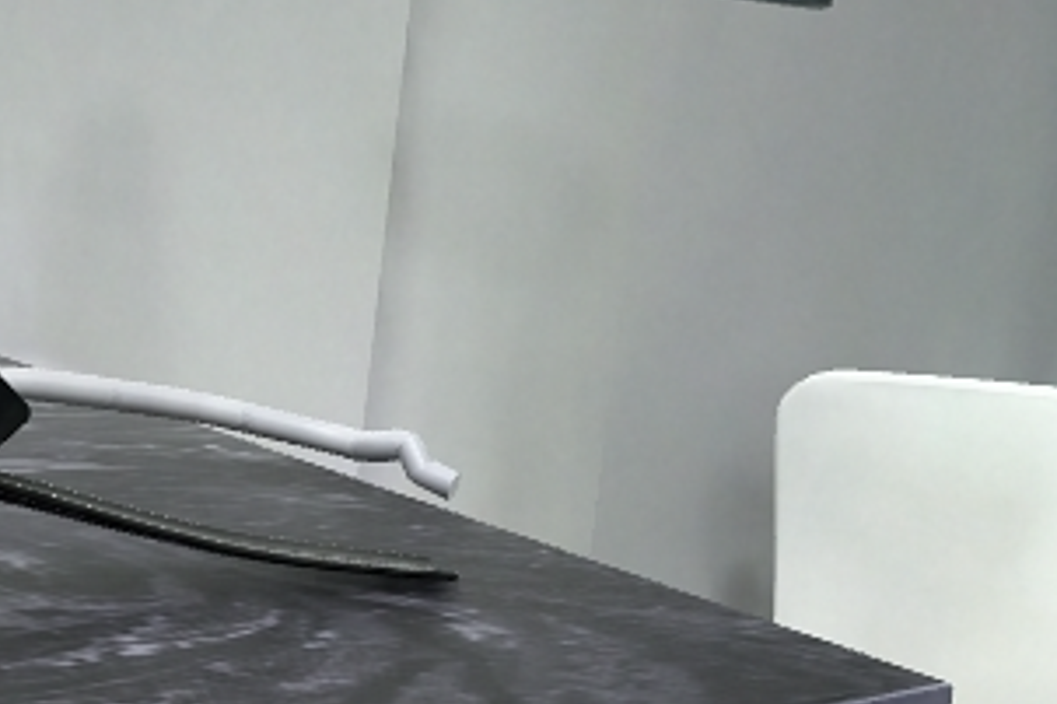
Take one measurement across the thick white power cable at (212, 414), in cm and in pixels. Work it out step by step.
Physical size ~ 11.9 cm
Endpoints: (14, 367), (461, 474)
Size in pixels = sqrt((461 - 14)**2 + (474 - 367)**2) = 460 px
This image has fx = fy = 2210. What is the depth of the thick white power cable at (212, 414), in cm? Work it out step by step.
Depth = focal length * physical size / size in pixels = 2210 * 11.9 / 460 = 57.2 cm
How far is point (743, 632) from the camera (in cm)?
50.6
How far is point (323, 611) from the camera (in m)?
0.476
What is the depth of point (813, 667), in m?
0.484
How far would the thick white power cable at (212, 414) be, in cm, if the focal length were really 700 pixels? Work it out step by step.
Depth = focal length * physical size / size in pixels = 700 * 11.9 / 460 = 18.1 cm
